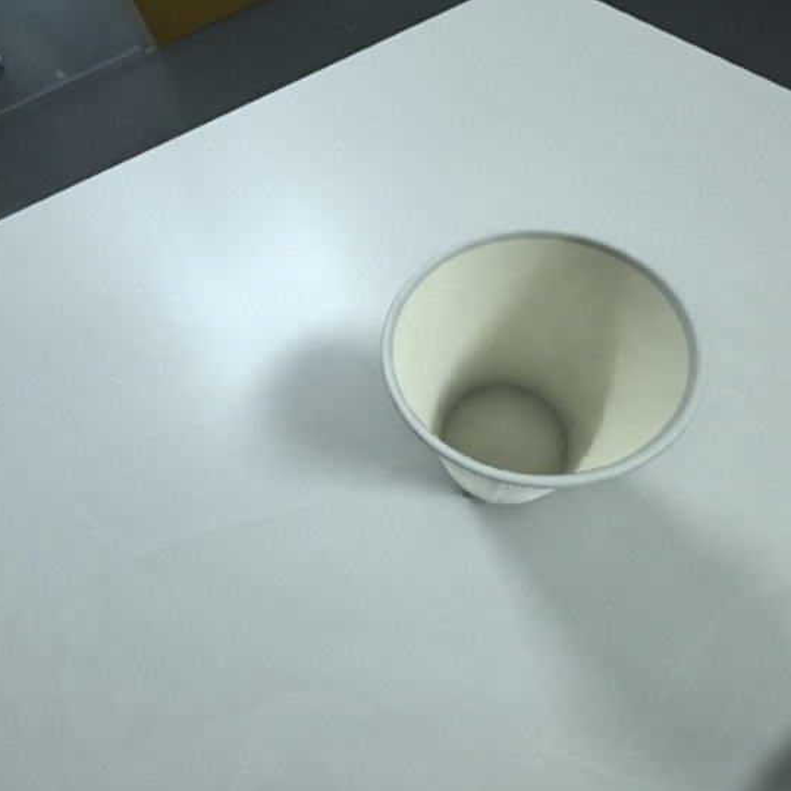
> The white cup at (504, 332): how wide (cm)? No need to be exact.
8 cm
